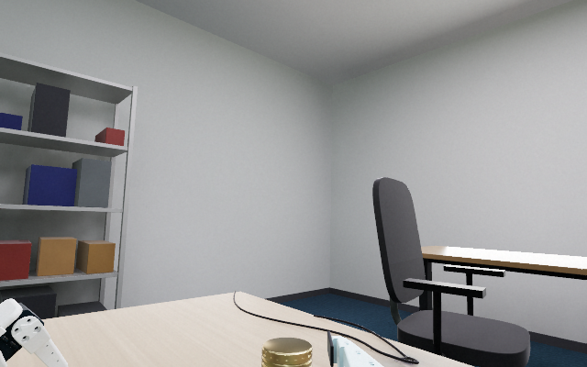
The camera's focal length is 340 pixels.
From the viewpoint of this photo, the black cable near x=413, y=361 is forty-nine centimetres away.
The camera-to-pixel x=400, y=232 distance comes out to one hundred fifty-seven centimetres.
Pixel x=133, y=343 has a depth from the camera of fifty-five centimetres.
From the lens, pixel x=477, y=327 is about one hundred forty-two centimetres away.
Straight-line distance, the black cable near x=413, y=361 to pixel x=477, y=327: one hundred sixteen centimetres.
